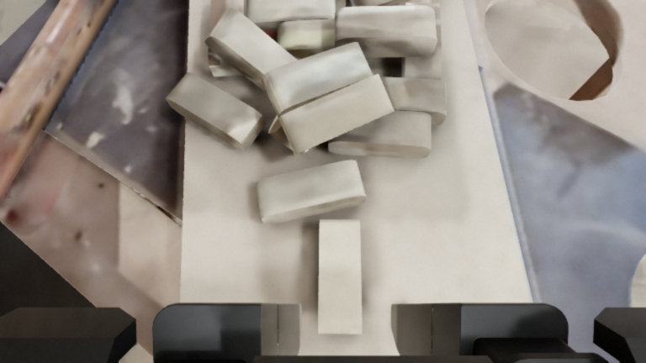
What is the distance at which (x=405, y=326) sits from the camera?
0.161 metres

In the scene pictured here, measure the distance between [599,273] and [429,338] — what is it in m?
0.185

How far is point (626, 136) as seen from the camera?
1.003 ft

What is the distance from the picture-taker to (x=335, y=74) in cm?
24.7

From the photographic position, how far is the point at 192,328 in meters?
0.115

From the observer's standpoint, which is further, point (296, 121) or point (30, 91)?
point (30, 91)

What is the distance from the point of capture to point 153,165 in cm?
29.8

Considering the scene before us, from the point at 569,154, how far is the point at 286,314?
238 mm

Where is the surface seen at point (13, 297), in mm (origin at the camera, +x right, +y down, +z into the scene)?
(-301, 113, 420)

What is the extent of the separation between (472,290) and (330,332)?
0.086 metres

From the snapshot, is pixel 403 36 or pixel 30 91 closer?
pixel 403 36

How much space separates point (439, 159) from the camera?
0.276 meters

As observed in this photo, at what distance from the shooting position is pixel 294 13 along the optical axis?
0.293 m

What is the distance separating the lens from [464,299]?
24.7cm

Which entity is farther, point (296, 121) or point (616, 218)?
point (616, 218)

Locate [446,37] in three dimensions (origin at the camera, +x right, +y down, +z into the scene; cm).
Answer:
(8.7, -10.2, 30.7)

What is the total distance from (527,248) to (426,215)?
0.068m
